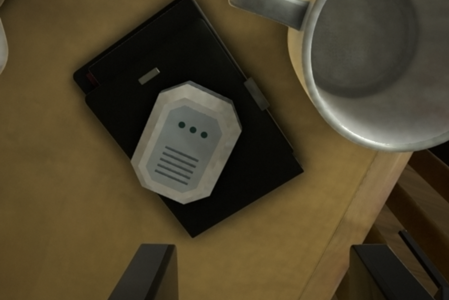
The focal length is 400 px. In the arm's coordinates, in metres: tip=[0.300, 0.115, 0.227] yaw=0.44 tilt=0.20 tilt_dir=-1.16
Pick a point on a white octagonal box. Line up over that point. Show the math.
White octagonal box: pixel (178, 160)
Going straight down, the gripper lands at: (252, 113)
Error right in the picture ≈ -0.038 m
Error up in the picture ≈ -0.019 m
Picture right, in the arm's axes = (cos(yaw), sin(yaw)) = (cos(0.44), sin(0.44)) = (0.905, 0.426)
Picture up, in the arm's axes = (-sin(yaw), cos(yaw)) = (-0.426, 0.905)
Move = error right * picture right + error up * picture up = -0.038 * (0.905, 0.426) + (-0.019) * (-0.426, 0.905) = (-0.026, -0.033) m
Goal = tip + move = (0.300, 0.115) + (-0.026, -0.033) = (0.274, 0.082) m
Distance to move = sqrt((-0.026)^2 + (-0.033)^2) = 0.042 m
Lined up to begin with (within 0.02 m)? 0.042 >= 0.02, so no
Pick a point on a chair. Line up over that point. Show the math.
Chair: pixel (433, 240)
Going straight down, the gripper lands at: (252, 113)
Error right in the picture ≈ 0.151 m
Error up in the picture ≈ -0.126 m
Picture right, in the arm's axes = (cos(yaw), sin(yaw)) = (cos(0.44), sin(0.44)) = (0.905, 0.426)
Picture up, in the arm's axes = (-sin(yaw), cos(yaw)) = (-0.426, 0.905)
Move = error right * picture right + error up * picture up = 0.151 * (0.905, 0.426) + (-0.126) * (-0.426, 0.905) = (0.190, -0.050) m
Goal = tip + move = (0.300, 0.115) + (0.190, -0.050) = (0.490, 0.065) m
Distance to move = sqrt(0.190^2 + (-0.050)^2) = 0.196 m
Lined up to begin with (within 0.02 m)? 0.196 >= 0.02, so no
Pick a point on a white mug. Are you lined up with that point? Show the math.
White mug: pixel (395, 13)
Going straight down, the gripper lands at: (252, 113)
Error right in the picture ≈ 0.076 m
Error up in the picture ≈ 0.053 m
Picture right, in the arm's axes = (cos(yaw), sin(yaw)) = (cos(0.44), sin(0.44)) = (0.905, 0.426)
Picture up, in the arm's axes = (-sin(yaw), cos(yaw)) = (-0.426, 0.905)
Move = error right * picture right + error up * picture up = 0.076 * (0.905, 0.426) + 0.053 * (-0.426, 0.905) = (0.046, 0.080) m
Goal = tip + move = (0.300, 0.115) + (0.046, 0.080) = (0.346, 0.195) m
Distance to move = sqrt(0.046^2 + 0.080^2) = 0.092 m
Lined up (within 0.02 m)? 0.092 >= 0.02, so no
